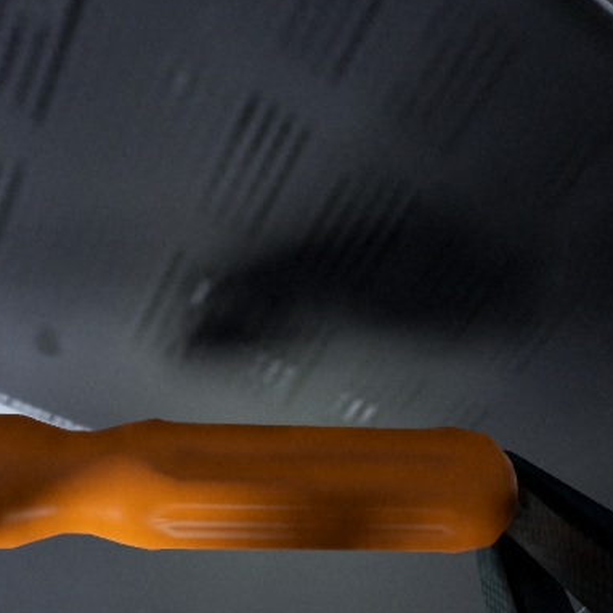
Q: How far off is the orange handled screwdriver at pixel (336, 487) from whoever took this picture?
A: 8.1 cm
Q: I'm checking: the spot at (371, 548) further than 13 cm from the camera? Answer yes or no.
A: no
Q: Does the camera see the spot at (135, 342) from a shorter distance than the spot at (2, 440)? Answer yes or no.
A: no
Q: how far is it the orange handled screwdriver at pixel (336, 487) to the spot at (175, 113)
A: 6.8 cm
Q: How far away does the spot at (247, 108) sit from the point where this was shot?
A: 10.8 cm
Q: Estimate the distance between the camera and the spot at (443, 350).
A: 13.0 cm
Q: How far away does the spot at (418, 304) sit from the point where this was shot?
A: 12.5 cm
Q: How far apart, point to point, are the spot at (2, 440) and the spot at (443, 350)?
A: 8.8 cm
